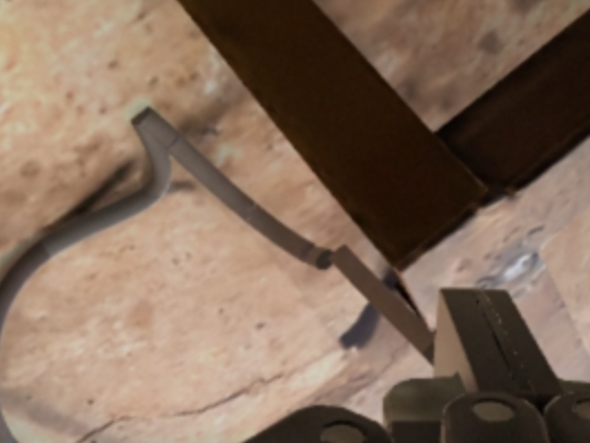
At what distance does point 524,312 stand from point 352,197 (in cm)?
6.9

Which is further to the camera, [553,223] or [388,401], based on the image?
[553,223]

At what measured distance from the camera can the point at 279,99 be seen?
278 mm

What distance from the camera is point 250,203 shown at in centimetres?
41.4

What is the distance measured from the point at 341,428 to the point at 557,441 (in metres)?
0.025

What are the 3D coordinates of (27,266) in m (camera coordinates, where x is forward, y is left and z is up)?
(0.392, 0.103, -0.017)

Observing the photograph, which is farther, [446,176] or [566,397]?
[446,176]

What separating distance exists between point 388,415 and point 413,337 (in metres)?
0.246

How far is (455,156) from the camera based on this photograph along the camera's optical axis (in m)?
0.255

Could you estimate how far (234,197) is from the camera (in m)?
0.411

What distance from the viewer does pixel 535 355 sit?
14.5 centimetres

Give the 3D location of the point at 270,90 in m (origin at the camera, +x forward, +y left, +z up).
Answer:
(0.280, 0.007, 0.036)

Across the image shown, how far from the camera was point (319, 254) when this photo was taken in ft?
1.302

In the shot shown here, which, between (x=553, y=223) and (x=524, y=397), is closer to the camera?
(x=524, y=397)

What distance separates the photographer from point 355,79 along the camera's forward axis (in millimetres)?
272

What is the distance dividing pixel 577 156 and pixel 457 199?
0.104ft

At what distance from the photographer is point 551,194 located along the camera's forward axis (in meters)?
0.259
